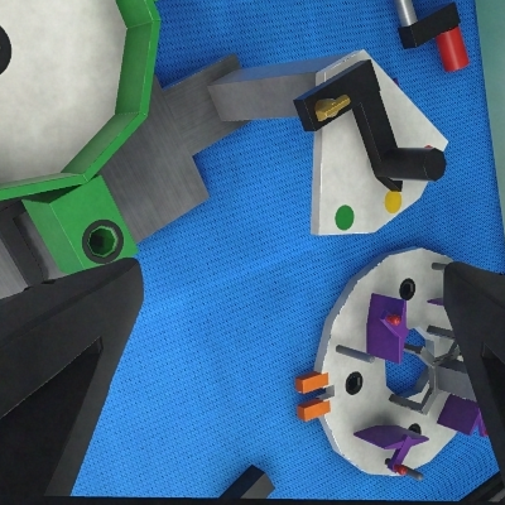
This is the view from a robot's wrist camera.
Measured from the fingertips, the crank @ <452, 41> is 14.5 in away.
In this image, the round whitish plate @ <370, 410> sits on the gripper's right.
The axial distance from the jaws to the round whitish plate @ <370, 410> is 8.7 in.
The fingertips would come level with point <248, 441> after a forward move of 7.0 in.
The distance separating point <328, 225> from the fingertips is 6.4 in.
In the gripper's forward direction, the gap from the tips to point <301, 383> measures 8.0 in.
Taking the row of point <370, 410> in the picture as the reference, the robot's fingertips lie above it.
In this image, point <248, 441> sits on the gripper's left.
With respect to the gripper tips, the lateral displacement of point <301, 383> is 0.3 in to the right.
